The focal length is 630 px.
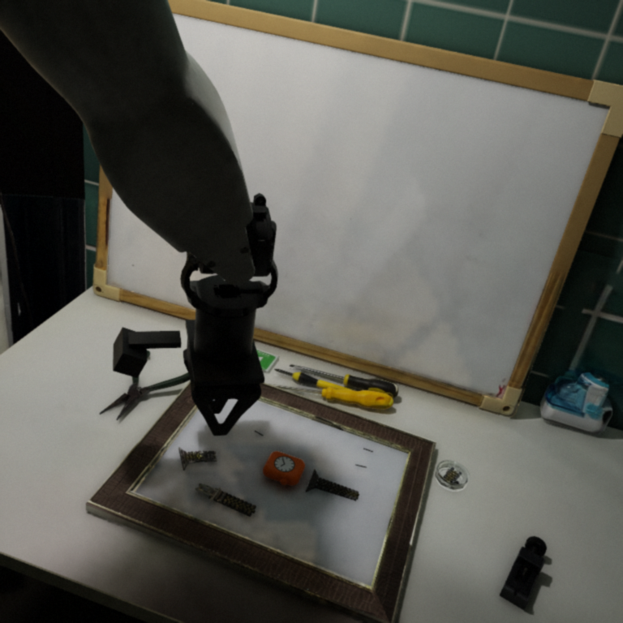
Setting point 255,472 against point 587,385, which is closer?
point 255,472

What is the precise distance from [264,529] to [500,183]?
465 millimetres

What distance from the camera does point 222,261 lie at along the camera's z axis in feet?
1.712

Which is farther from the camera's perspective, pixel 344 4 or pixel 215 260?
pixel 344 4

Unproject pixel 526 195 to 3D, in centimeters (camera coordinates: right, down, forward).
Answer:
(24.9, -13.4, 73.6)

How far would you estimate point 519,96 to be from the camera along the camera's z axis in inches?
27.53

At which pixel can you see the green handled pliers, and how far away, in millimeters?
(134, 394), 749 millimeters

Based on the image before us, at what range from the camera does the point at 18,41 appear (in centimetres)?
38.2

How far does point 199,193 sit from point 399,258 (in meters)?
0.385

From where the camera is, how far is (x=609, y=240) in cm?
75.5

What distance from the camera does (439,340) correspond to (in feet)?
2.720

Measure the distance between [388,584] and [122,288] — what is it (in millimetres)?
564

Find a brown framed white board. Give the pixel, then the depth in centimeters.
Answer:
(332, 544), 61.9 centimeters

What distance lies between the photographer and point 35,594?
130.8cm

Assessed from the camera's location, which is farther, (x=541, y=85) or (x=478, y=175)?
(x=478, y=175)

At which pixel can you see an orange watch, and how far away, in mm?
(281,462), 682 mm

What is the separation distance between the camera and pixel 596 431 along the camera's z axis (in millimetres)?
829

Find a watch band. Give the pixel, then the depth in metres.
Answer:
(205,455), 0.686 metres

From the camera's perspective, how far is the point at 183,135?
43.6 cm

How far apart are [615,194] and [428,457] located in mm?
372

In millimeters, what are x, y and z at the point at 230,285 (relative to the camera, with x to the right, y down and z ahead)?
(-77, -24, 607)
